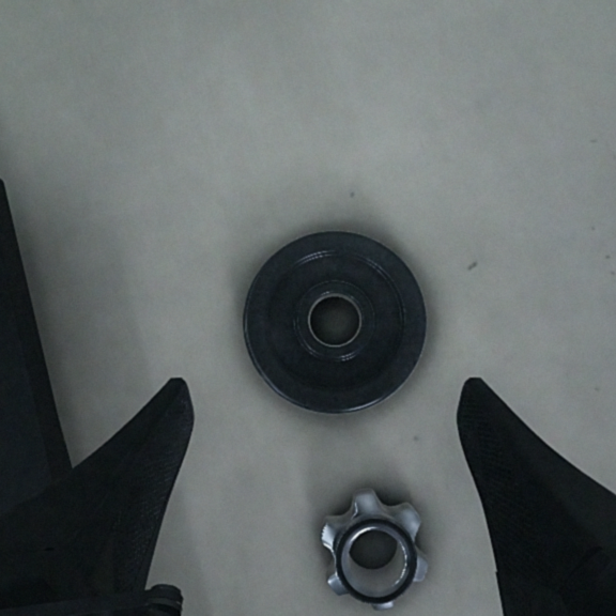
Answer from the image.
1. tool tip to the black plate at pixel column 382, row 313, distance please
From the end effector fingertips to the black plate at pixel column 382, row 313 it is 6.6 cm.
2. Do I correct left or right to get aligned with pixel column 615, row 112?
From the hand's current position, pixel column 615, row 112 is to the right.
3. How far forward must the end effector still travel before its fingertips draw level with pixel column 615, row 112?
The along-axis distance from the fingertips to pixel column 615, row 112 works out to 14.1 cm.
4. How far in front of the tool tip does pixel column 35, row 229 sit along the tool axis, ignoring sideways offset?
The approach-axis offset between the TCP and pixel column 35, row 229 is 9.9 cm.
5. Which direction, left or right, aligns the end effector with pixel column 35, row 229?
Pixel column 35, row 229 lies to the gripper's left.
